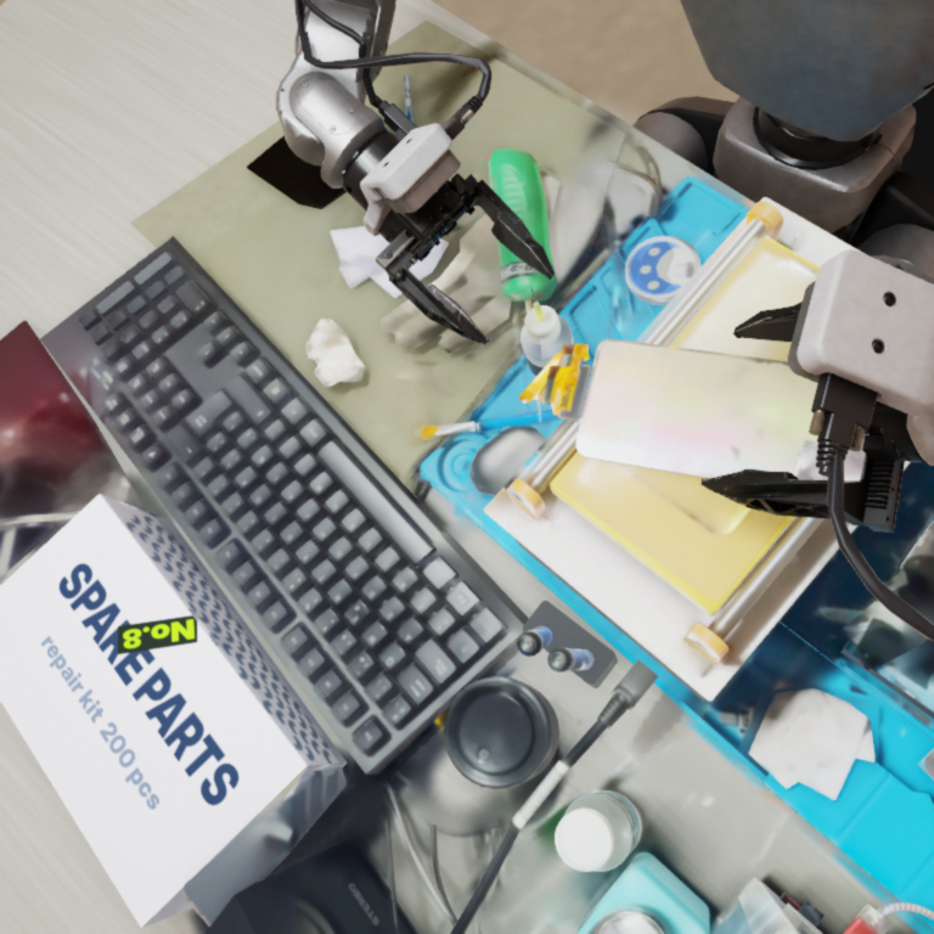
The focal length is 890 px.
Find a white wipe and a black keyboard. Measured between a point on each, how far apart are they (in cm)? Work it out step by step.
White wipe: at (814, 746), depth ≈ 52.5 cm
Black keyboard: at (383, 646), depth ≈ 59.5 cm
Offset in the image plane ≈ 26.3 cm
Depth offset = 59.5 - 52.5 = 7.0 cm
Total distance = sqrt(offset in the image plane^2 + depth offset^2) = sqrt(26.3^2 + 7.0^2) = 27.2 cm
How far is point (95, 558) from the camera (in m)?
0.595
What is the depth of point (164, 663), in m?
0.560
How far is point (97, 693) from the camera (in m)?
0.563
